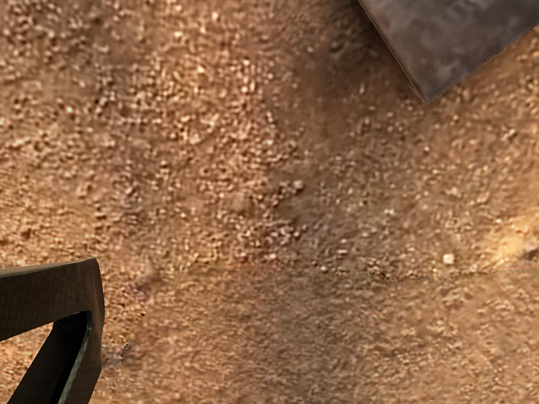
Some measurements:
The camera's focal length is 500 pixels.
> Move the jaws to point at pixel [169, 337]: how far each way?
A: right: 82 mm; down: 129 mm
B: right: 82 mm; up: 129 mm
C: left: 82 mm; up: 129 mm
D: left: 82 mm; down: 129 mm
D
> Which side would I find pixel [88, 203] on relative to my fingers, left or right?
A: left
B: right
A
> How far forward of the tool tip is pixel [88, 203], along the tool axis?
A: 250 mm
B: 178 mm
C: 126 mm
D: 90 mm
B
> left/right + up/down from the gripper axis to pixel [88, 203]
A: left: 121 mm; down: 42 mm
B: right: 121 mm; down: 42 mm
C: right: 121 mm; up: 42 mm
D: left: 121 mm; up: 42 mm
A
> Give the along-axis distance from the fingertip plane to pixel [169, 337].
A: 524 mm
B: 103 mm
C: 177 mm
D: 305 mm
C
